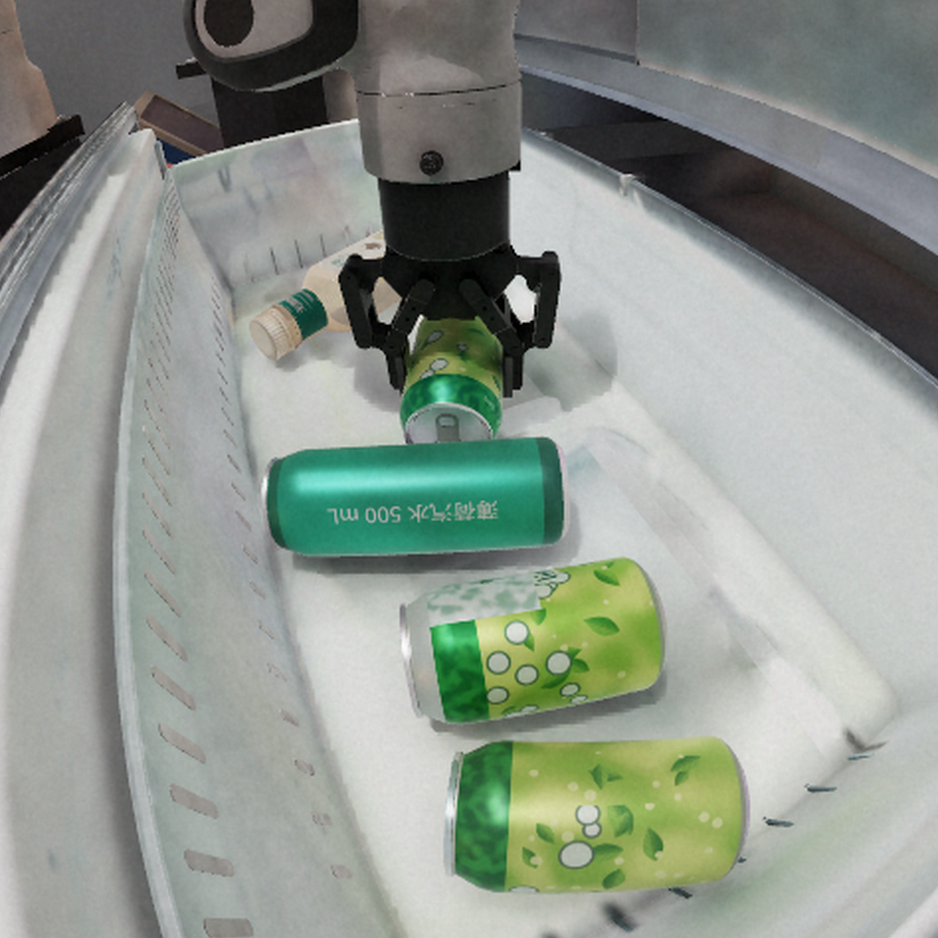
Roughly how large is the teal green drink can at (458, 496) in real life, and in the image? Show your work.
True size ≈ 16.4 cm
Opposite edges: (261, 507), (569, 490)
Apparent size = √((569 - 261)² + (507 - 490)²) = 308 px
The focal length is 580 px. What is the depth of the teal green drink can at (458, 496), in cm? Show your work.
Distance = focal length × true size / apparent size = 580 × 16.4 / 308 = 30.9 cm
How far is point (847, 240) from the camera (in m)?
0.755
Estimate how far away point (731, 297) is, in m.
0.322
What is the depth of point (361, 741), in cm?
24.8
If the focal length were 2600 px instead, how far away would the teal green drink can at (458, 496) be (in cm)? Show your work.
Distance = focal length × true size / apparent size = 2600 × 16.4 / 308 = 138.4 cm
